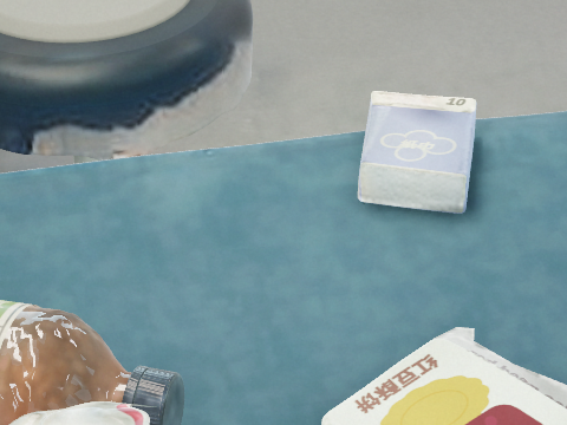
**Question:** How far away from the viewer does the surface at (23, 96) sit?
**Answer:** 149.6 cm

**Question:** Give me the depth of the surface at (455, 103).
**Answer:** 87.1 cm

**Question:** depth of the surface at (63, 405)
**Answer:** 64.5 cm

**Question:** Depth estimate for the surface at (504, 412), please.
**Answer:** 66.5 cm

